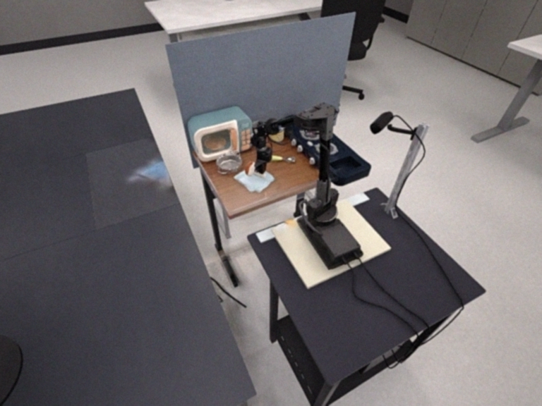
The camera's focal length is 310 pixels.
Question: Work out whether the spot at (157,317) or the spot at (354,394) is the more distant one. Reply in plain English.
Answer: Depth comparison of the spot at (157,317) and the spot at (354,394): the farther is the spot at (354,394).

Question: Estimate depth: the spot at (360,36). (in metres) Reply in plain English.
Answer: Measured from the camera, the spot at (360,36) is 2.41 meters away.

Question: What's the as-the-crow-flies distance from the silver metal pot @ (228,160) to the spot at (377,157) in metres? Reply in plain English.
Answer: distance from the silver metal pot @ (228,160) to the spot at (377,157) is roughly 1.49 meters

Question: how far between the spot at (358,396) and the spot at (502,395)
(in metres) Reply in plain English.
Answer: The 3D distance between the spot at (358,396) and the spot at (502,395) comes to 0.60 meters.

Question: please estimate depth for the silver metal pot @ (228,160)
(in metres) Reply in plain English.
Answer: The camera depth at the silver metal pot @ (228,160) is 1.25 meters.

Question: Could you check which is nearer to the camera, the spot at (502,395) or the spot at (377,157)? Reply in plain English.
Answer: Of the spot at (502,395) and the spot at (377,157), the one in front from the camera's view is the spot at (502,395).

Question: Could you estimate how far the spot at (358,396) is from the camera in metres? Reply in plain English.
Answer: Seen from the camera, the spot at (358,396) lies at a depth of 1.28 meters.

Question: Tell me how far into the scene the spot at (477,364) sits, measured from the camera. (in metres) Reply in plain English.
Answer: The camera depth at the spot at (477,364) is 1.36 meters.

